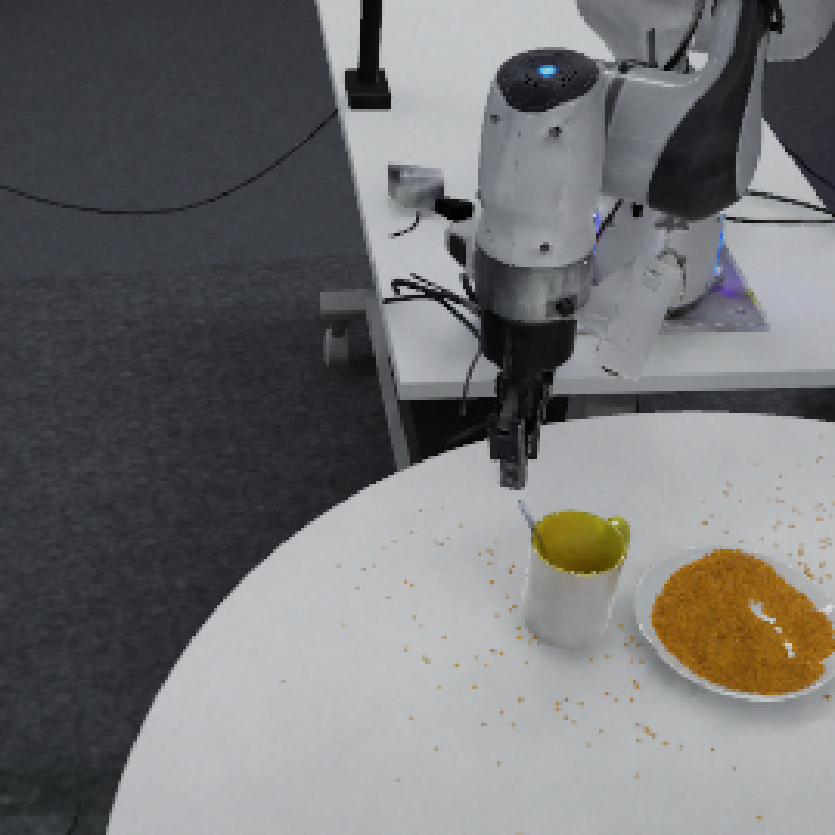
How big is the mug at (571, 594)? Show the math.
Real span ≈ 12.2 cm
Endpoints: (562, 648), (585, 512)
Apparent span = √((585 − 562)² + (648 − 512)²) = 138 px
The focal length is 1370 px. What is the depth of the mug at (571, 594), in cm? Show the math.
Depth = focal length × real span ÷ apparent span = 1370 × 12.2 ÷ 138 = 121.1 cm
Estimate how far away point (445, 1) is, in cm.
224.2
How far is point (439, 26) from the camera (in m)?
2.17
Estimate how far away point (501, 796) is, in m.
1.10
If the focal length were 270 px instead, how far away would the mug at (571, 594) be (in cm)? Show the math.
Depth = focal length × real span ÷ apparent span = 270 × 12.2 ÷ 138 = 23.9 cm
